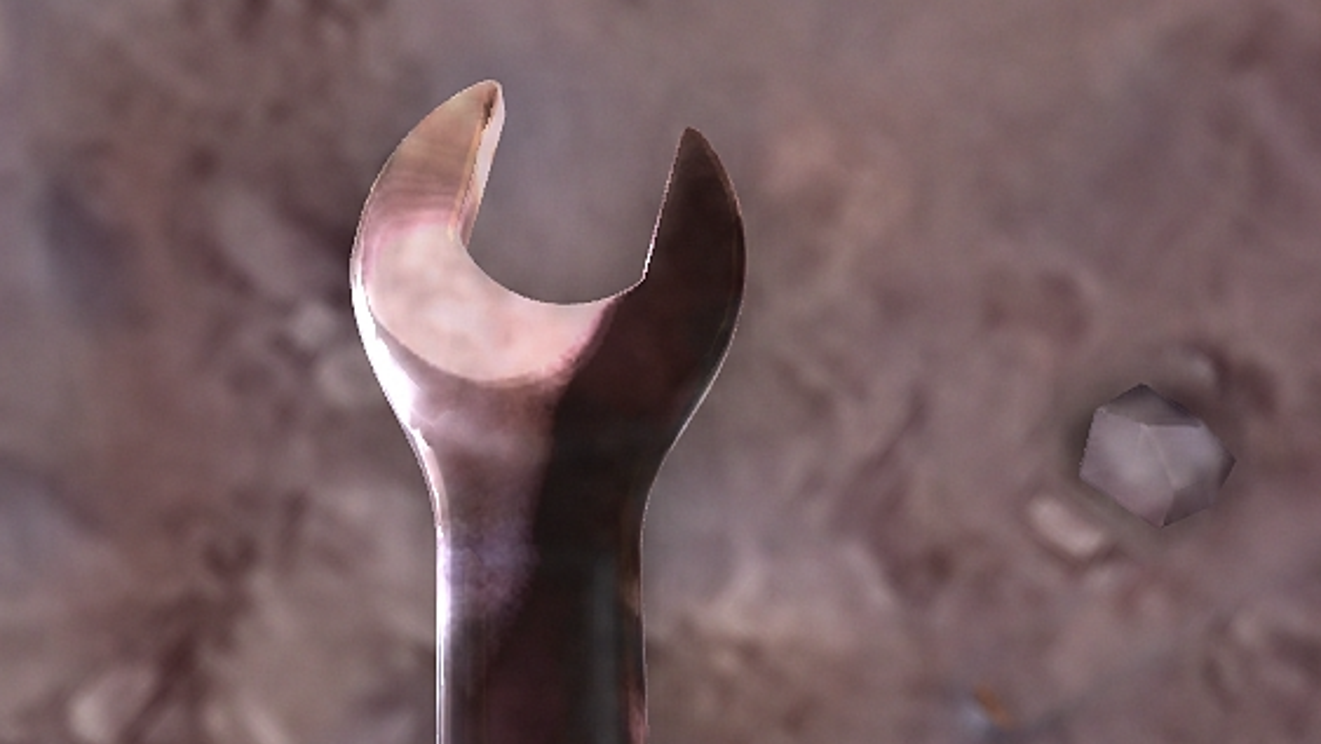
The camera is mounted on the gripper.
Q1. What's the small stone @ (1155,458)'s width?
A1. about 0.5 inches

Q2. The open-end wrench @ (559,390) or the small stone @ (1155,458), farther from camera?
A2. the small stone

